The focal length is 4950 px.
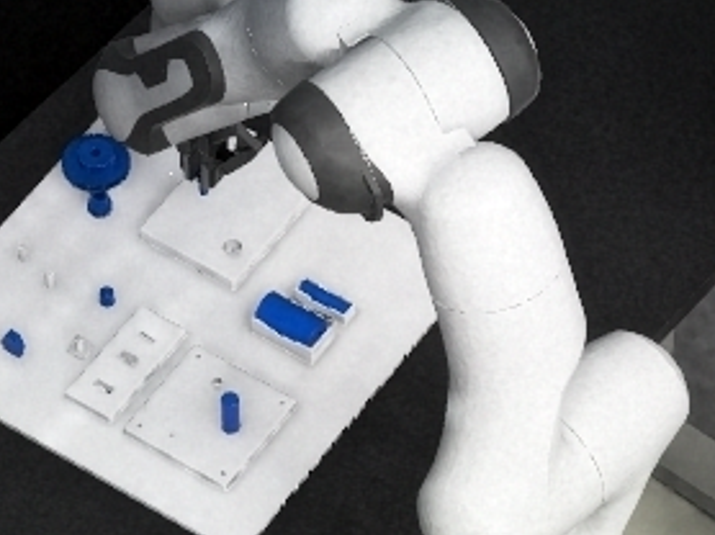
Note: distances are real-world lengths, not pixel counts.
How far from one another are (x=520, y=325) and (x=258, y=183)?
0.753 metres

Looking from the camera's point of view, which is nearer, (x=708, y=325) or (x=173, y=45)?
(x=173, y=45)

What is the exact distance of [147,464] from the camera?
4341 millimetres

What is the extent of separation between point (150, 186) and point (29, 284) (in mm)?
154

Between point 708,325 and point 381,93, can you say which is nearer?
point 381,93

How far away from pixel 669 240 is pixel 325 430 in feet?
1.244

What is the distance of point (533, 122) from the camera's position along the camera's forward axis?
4.577 metres

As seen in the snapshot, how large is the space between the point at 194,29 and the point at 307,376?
50.1 cm

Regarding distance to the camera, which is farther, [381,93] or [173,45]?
[173,45]

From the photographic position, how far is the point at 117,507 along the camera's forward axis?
4321 mm

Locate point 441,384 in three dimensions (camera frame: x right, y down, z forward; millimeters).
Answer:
(74, 104, 4400)

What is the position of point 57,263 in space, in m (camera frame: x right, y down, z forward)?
(-0.271, -0.003, 4.471)

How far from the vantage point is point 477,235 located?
3751 mm

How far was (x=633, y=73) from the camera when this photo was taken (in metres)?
4.611

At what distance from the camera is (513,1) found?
4663 millimetres

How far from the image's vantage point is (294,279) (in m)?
4.461

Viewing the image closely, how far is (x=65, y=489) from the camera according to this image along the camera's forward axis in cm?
433.2
